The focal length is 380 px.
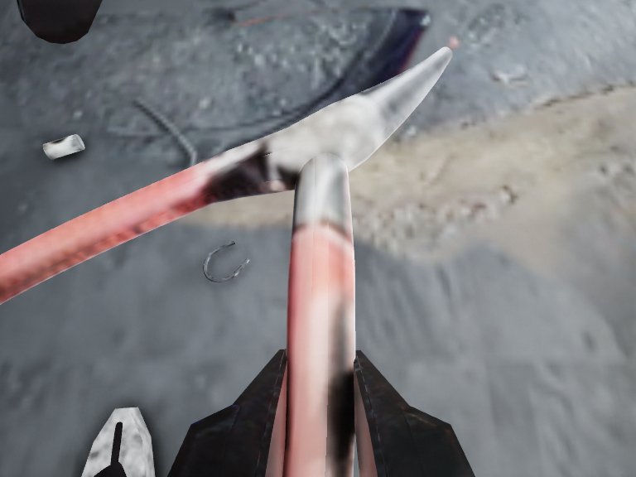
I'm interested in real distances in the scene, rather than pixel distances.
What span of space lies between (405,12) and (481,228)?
0.16m

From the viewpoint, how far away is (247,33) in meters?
0.25

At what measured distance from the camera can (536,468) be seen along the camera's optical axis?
16.0 centimetres

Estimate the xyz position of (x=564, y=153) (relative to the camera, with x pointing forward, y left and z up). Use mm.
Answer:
(216, -142, 49)

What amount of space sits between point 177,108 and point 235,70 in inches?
1.73

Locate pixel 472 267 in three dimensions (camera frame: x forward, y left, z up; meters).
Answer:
(0.192, -0.079, -0.015)

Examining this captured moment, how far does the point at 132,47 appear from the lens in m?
0.25

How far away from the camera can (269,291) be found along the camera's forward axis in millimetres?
188

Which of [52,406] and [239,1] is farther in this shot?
[239,1]

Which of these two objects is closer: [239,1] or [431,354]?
[431,354]

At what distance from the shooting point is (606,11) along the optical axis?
256mm

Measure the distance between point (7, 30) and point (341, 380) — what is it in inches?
12.78

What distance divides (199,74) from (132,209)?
0.18m

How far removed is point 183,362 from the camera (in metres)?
0.18

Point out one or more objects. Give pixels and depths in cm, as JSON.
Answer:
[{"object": "pliers", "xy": [318, 439], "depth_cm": 7.2}, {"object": "small whitish cylinder", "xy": [57, 150], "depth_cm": 20.9}]

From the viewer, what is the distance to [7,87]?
9.26 inches

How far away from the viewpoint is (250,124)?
0.22 metres

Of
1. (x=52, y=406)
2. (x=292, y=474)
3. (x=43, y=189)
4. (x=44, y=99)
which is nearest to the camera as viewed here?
(x=292, y=474)
